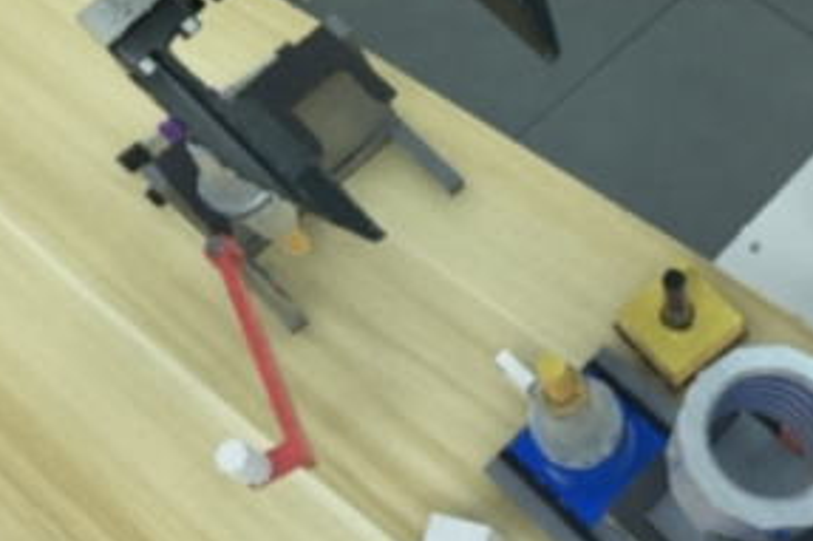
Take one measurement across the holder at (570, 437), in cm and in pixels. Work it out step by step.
Physical span ≈ 4.4 cm
Opposite edges: (554, 461), (594, 379)
Span in the image = √((594 − 554)² + (461 − 379)²) = 91 px
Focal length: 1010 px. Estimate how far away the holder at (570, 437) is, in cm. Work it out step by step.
Depth = focal length × physical span ÷ span in the image = 1010 × 4.4 ÷ 91 = 48.8 cm
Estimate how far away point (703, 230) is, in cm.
140.2
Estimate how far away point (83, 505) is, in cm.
59.5
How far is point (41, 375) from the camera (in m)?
0.636
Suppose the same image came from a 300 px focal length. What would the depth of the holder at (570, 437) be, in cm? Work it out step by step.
Depth = focal length × physical span ÷ span in the image = 300 × 4.4 ÷ 91 = 14.5 cm
